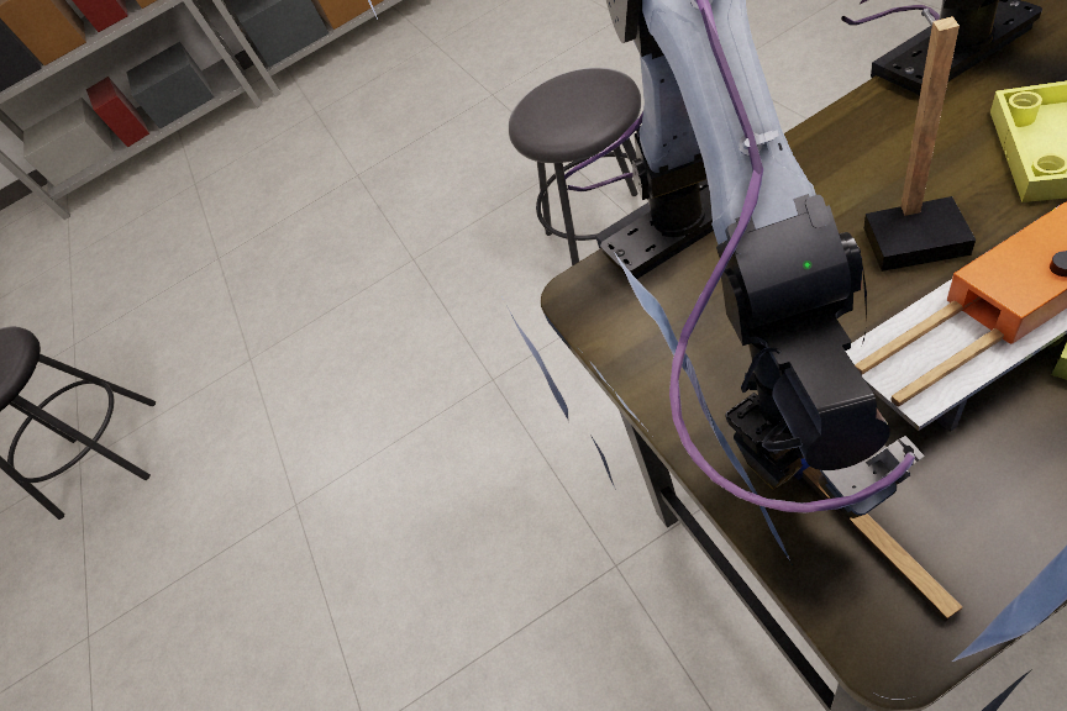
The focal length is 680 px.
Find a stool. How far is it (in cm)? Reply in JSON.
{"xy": [552, 131], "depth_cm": 156.7}
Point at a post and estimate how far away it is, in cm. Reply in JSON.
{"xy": [912, 236], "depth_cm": 74.7}
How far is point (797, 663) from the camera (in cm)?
105.5
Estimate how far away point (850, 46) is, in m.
2.148
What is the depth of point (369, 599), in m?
1.535
